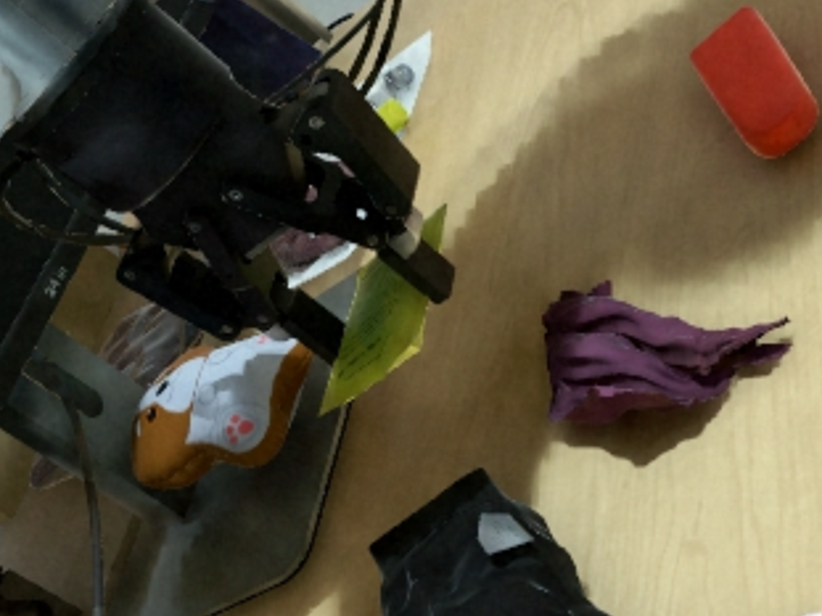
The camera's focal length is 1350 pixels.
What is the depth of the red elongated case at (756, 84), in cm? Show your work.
Actual size ≈ 4.0 cm
Endpoints: (722, 108), (792, 61)
Size in pixels = √((792 − 722)² + (108 − 61)²) = 84 px
Depth = focal length × actual size ÷ size in pixels = 1350 × 4.0 ÷ 84 = 64.3 cm
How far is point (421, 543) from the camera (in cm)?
56.1
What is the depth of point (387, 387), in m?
0.777
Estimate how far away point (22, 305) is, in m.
0.730
